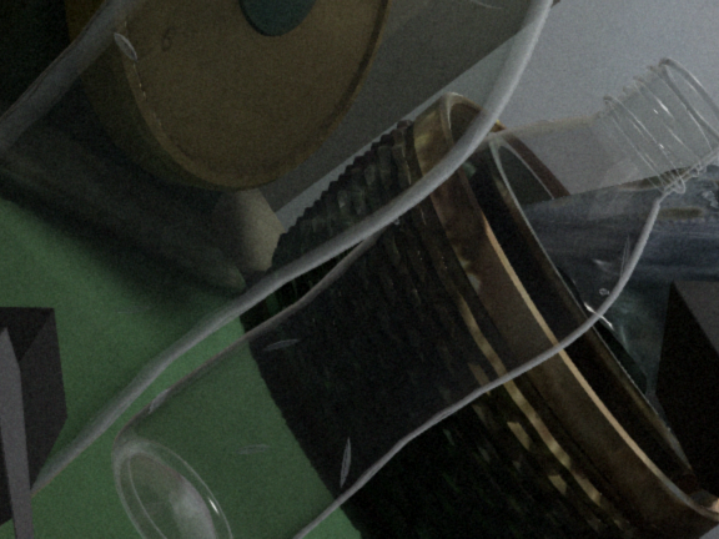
Question: I need to know: is the clear plastic bottle at (426, 296) nearer the camera than the spot at pixel (718, 351) is?
A. Yes
B. No
Answer: B.

Question: I need to know: is the spot at pixel (96, 518) nearer the camera than the spot at pixel (11, 18) is?
A. No
B. Yes
Answer: B.

Question: I need to know: is the spot at pixel (421, 448) nearer the camera than the spot at pixel (573, 72) is?
A. No
B. Yes
Answer: B.

Question: In this picture, how far from the camera is the spot at pixel (537, 520)?
A. 47.8 cm
B. 91.6 cm
C. 25.0 cm
D. 175.3 cm
Answer: A.

Question: the depth at the spot at pixel (588, 468)?
A. 103.9 cm
B. 48.0 cm
Answer: B.

Question: Estimate the true distance between the clear plastic bottle at (426, 296) and the spot at pixel (421, 448).
A. 20.0 cm
B. 10.2 cm
Answer: A.

